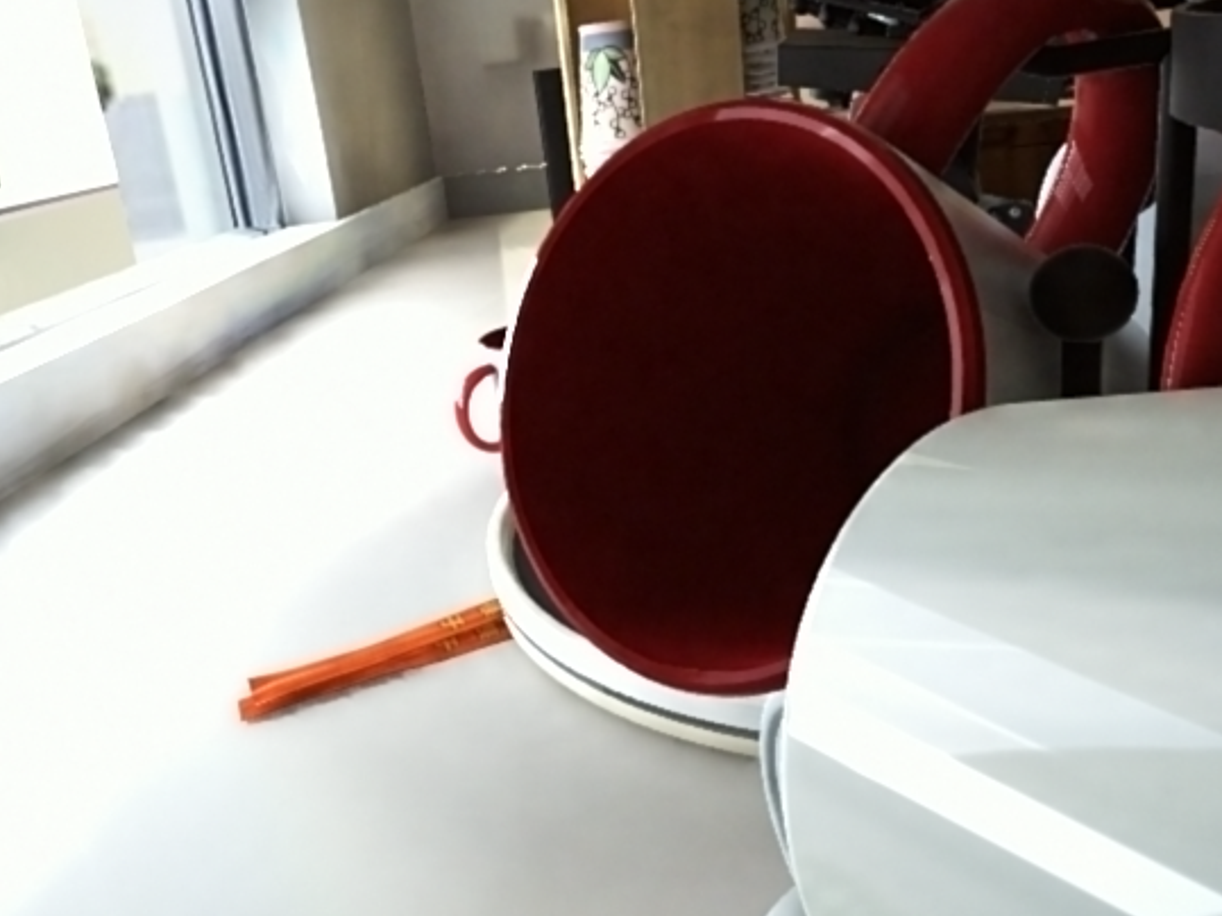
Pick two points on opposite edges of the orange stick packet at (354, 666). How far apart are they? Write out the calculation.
Real span: about 15.8 cm
Endpoints: (238, 705), (502, 618)
Span in pixels = sqrt((502 - 238)^2 + (705 - 618)^2) = 278 px
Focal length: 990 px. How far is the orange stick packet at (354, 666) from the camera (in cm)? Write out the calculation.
Depth = focal length * real span / span in pixels = 990 * 15.8 / 278 = 56.3 cm
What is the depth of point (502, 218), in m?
2.335
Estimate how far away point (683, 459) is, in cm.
20.2
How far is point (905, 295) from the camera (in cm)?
22.3
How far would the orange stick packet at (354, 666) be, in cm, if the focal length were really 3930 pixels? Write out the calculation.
Depth = focal length * real span / span in pixels = 3930 * 15.8 / 278 = 223.4 cm
